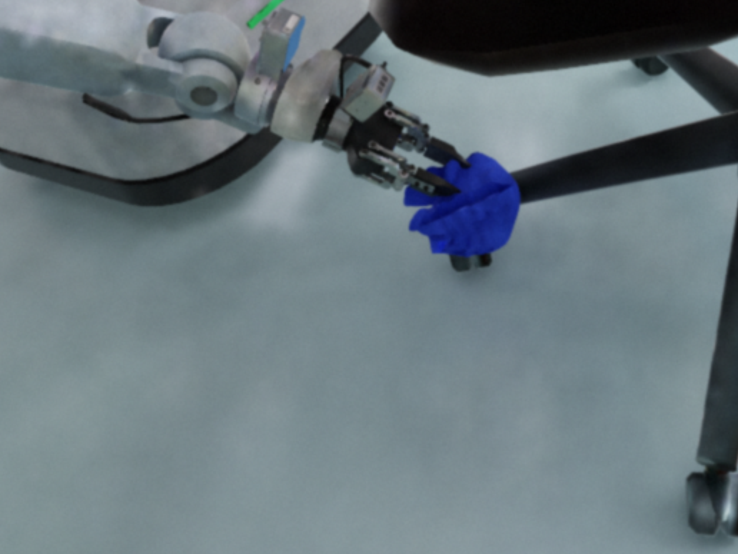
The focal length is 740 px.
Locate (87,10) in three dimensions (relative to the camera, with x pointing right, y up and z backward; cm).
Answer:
(-26.1, 25.0, -70.8)

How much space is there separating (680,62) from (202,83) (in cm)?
53.0

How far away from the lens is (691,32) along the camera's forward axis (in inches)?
14.02

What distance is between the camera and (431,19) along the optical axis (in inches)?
15.25

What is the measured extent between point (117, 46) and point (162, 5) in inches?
11.94

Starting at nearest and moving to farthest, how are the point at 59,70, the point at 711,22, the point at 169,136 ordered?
the point at 711,22
the point at 59,70
the point at 169,136

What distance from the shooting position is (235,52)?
746 mm

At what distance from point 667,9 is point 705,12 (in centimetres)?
1.8

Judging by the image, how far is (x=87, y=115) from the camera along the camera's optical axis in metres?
0.953

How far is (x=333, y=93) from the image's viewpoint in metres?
0.777

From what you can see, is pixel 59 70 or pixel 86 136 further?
pixel 86 136

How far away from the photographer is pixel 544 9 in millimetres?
362

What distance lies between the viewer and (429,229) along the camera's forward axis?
773mm

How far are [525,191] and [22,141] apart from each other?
772 millimetres

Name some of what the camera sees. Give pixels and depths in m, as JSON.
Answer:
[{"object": "blue cloth", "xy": [458, 229], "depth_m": 0.763}]

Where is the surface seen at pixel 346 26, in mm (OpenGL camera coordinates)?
(-32, 384, -1132)

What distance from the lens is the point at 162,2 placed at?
978mm

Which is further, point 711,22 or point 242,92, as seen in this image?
point 242,92
